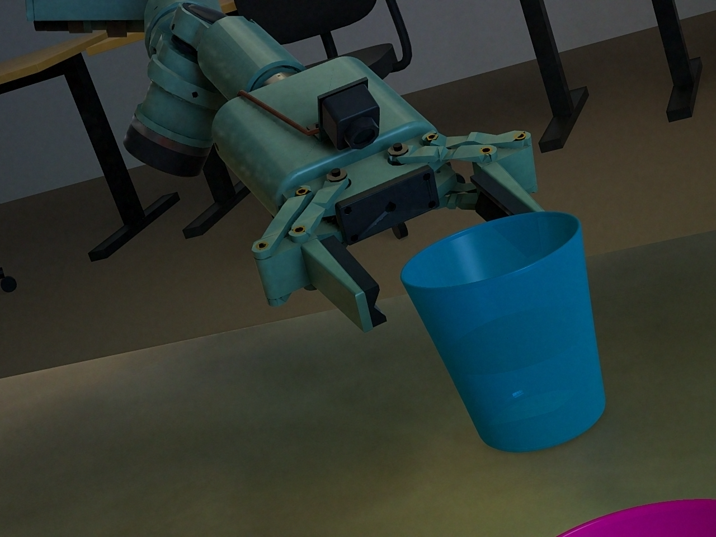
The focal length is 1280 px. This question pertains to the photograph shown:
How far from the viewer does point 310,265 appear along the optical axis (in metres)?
0.61

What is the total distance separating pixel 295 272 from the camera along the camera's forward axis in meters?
0.61

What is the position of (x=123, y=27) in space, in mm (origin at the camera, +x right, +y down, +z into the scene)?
(-201, -207, 1105)

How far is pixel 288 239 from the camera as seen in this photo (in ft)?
2.01

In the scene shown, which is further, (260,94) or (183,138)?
(183,138)

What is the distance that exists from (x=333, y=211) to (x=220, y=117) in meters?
0.12

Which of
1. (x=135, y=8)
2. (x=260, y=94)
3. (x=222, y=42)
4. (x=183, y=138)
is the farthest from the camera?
(x=135, y=8)

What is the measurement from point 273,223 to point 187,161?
0.25m

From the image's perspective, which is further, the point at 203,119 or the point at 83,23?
the point at 83,23

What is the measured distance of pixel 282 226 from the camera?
0.61m

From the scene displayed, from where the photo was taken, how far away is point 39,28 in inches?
43.51

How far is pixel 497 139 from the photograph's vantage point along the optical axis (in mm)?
642

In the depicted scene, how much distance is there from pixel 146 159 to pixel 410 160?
260mm

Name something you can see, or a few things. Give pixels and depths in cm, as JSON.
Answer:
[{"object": "blue plastic cup", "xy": [518, 352], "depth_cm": 51.3}]

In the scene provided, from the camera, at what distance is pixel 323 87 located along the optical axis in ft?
2.32

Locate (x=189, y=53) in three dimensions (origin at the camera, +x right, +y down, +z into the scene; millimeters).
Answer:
(-110, -140, 839)

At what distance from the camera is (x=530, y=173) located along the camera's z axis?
2.121 ft

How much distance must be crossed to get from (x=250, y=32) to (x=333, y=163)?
6.51 inches
